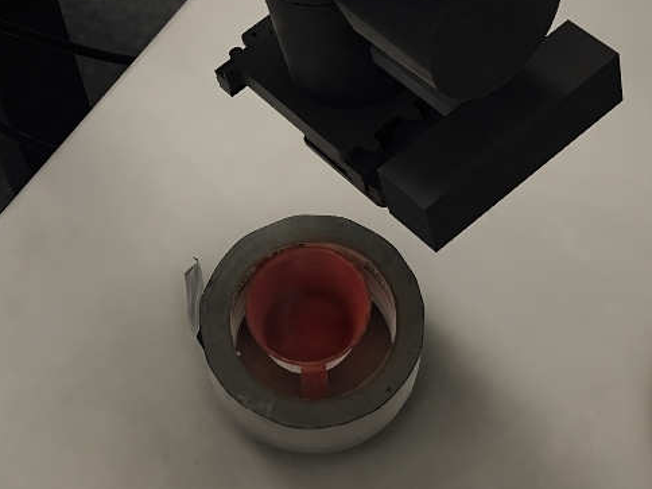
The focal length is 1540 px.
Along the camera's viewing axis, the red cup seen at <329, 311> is 751 mm out.
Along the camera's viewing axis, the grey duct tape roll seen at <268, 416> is 684 mm out.
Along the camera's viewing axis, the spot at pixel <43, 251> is 764 mm out.
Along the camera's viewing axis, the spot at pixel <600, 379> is 741 mm out.
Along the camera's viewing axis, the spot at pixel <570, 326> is 751 mm out.
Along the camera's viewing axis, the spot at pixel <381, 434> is 732 mm out.
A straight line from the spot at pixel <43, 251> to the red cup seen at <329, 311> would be 144 mm long.
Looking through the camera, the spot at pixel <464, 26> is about 473 mm away.
